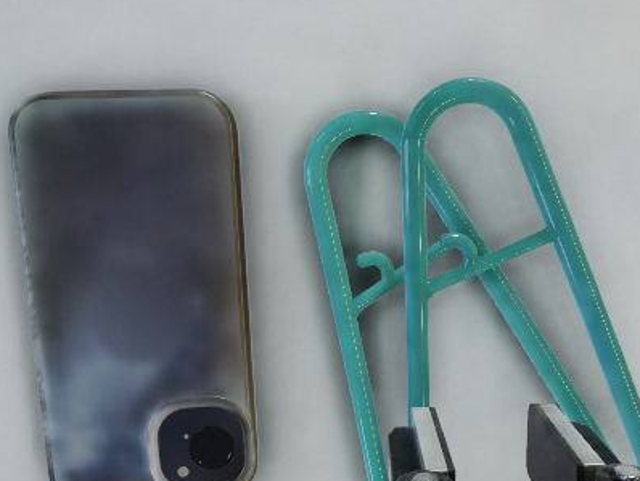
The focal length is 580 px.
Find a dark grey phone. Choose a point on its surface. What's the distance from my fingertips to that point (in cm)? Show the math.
Where the fingertips would meet: at (479, 436), depth ≈ 16.3 cm
Dark grey phone: at (158, 320), depth ≈ 21.4 cm
Ahead = object depth - fingertip depth = 21.4 - 16.3 = 5.1 cm
Right of the fingertips ≈ -10.7 cm
Down from the fingertips ≈ -3.0 cm
Total distance = √(ahead² + right² + down²) = √(5.1² + (-10.7)² + (-3.0)²) = 12.2 cm
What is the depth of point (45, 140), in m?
0.202
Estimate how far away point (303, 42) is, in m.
0.215
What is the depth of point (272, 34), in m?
0.214
